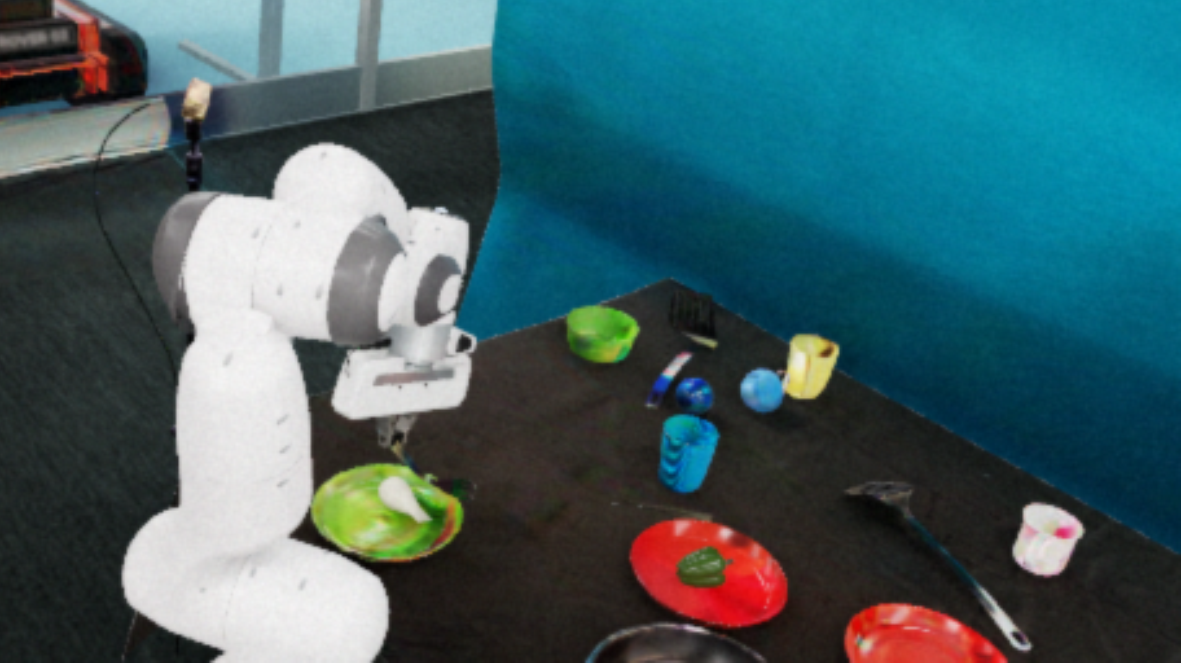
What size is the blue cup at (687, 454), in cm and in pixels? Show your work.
Actual span ~ 10.0 cm
Edges: (684, 491), (692, 417)
Span in the image = sqrt((692 - 684)**2 + (491 - 417)**2) = 74 px
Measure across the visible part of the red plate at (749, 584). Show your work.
Actual span ~ 18.5 cm
Edges: (635, 573), (784, 573)
Span in the image = 784 - 635 = 149 px
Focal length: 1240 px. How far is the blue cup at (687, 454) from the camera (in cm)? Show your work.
Depth = focal length * actual span / span in the image = 1240 * 10.0 / 74 = 167.6 cm
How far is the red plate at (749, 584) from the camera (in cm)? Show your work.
Depth = focal length * actual span / span in the image = 1240 * 18.5 / 149 = 154.0 cm
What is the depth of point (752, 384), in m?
1.885
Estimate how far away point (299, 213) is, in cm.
103.3
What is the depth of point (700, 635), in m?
1.383
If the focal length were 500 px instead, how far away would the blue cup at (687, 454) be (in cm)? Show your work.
Depth = focal length * actual span / span in the image = 500 * 10.0 / 74 = 67.6 cm
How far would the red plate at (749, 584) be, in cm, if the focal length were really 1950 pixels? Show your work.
Depth = focal length * actual span / span in the image = 1950 * 18.5 / 149 = 242.1 cm
